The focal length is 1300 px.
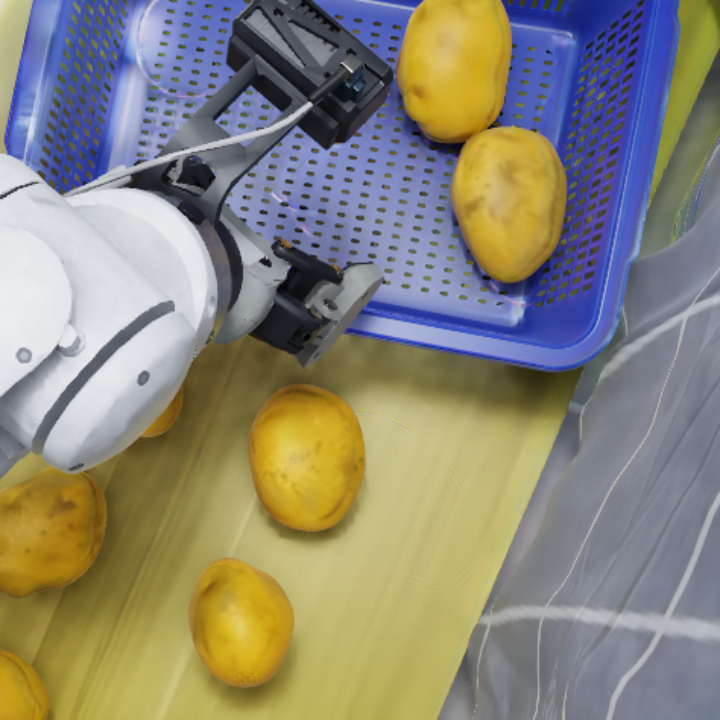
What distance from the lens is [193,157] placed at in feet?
2.13

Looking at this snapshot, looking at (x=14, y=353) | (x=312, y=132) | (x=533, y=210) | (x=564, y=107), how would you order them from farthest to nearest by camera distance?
1. (x=564, y=107)
2. (x=533, y=210)
3. (x=312, y=132)
4. (x=14, y=353)

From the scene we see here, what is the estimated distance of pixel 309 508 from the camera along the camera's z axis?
2.445ft

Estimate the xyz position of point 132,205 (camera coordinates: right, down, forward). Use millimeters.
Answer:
(-90, -61, 514)

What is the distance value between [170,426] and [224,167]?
0.861 ft

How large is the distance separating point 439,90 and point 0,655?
1.366 ft

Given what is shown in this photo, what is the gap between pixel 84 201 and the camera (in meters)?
0.51

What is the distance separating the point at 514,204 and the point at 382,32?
15.6 centimetres

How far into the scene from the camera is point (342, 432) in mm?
757

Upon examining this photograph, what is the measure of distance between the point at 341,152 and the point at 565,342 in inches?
7.96

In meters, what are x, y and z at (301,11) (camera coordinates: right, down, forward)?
(-0.026, -0.147, 0.568)

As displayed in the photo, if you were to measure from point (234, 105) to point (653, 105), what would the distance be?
0.25 m

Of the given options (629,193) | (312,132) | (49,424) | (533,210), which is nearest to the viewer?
(49,424)

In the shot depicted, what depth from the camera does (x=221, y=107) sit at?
0.56 meters

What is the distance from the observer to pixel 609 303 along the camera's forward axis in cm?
71.4

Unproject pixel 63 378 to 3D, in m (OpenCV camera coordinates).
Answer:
(-0.099, 0.006, 0.429)

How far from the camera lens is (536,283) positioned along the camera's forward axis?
0.81 m

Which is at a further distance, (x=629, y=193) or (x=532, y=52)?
(x=532, y=52)

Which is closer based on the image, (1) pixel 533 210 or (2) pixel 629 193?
(2) pixel 629 193

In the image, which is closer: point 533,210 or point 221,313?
point 221,313

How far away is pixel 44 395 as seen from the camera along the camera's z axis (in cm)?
43.1

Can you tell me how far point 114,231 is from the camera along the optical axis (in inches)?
20.36

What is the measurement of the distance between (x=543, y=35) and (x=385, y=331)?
25.1cm
